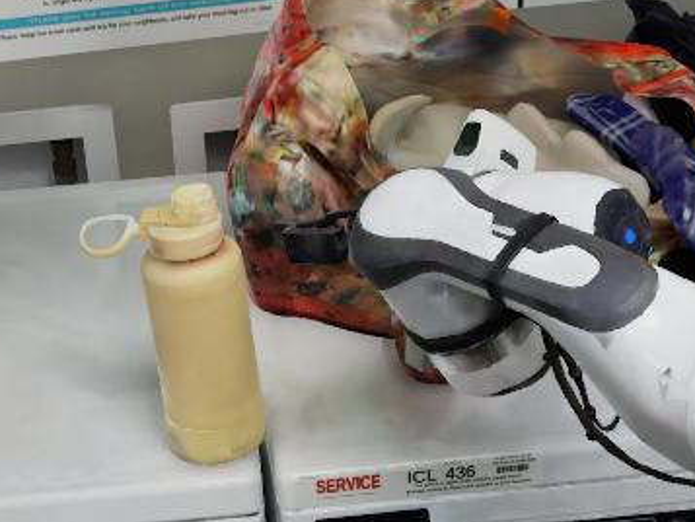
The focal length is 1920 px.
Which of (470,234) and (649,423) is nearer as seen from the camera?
(649,423)

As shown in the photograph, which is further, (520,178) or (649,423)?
(520,178)

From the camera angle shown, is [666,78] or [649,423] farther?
[666,78]

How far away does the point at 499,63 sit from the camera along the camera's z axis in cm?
213.5

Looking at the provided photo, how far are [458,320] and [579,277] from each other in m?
0.146

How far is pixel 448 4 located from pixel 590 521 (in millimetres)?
589

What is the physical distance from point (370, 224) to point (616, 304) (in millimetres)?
208

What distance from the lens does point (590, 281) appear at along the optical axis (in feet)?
3.914

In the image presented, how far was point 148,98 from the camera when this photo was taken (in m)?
2.393

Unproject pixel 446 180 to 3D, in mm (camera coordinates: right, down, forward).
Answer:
(67, -55, 1318)

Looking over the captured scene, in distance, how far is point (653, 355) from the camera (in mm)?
1167

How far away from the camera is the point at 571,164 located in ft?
6.220

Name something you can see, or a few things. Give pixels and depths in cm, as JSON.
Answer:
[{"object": "blue checked shirt", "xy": [672, 180], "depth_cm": 185.1}, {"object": "yellow water bottle", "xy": [205, 371], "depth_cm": 171.5}]

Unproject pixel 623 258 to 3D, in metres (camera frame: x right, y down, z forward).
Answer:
(0.170, -0.002, 1.198)

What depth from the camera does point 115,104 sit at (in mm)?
2390

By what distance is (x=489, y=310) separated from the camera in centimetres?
132.7

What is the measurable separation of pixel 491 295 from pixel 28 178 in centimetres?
136.8

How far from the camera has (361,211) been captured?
1334 millimetres
